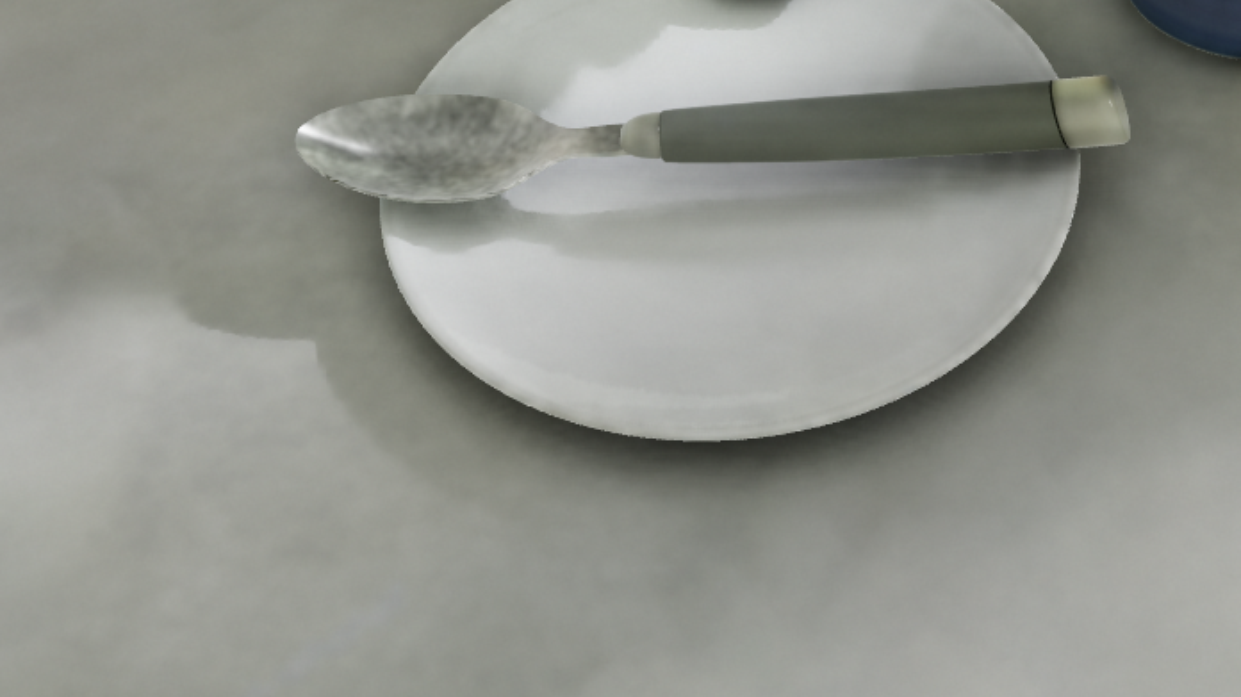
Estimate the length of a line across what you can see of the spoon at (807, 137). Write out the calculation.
Real span ≈ 16.5 cm
Edges: (297, 152), (1130, 129)
Span in the image = √((1130 - 297)² + (152 - 129)²) = 833 px
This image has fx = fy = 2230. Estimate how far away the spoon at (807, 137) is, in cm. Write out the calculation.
Depth = focal length × real span / span in the image = 2230 × 16.5 / 833 = 44.2 cm
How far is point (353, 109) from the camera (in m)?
0.46
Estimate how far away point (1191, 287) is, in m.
0.43
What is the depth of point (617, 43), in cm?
48.4
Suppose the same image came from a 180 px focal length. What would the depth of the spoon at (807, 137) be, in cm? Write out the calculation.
Depth = focal length × real span / span in the image = 180 × 16.5 / 833 = 3.6 cm
